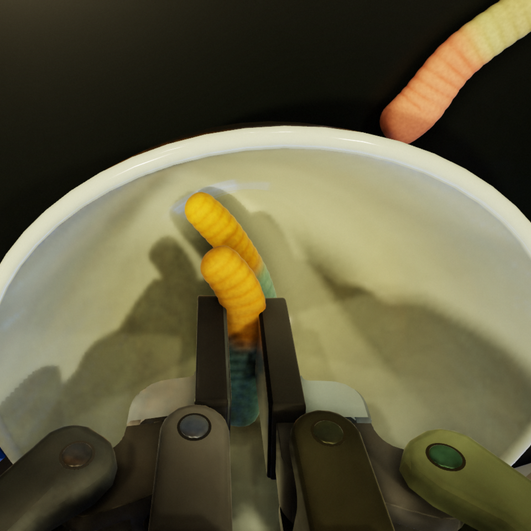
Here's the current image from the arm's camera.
Prompt: What's the approach distance from the fingertips to the gummy worm located at <465, 49>? Answer in mm.
Response: 25

Prompt: how far is the gummy worm located at <465, 49> off the gripper centerline, left or right? Answer in mm. Count right as positive.
Response: 51

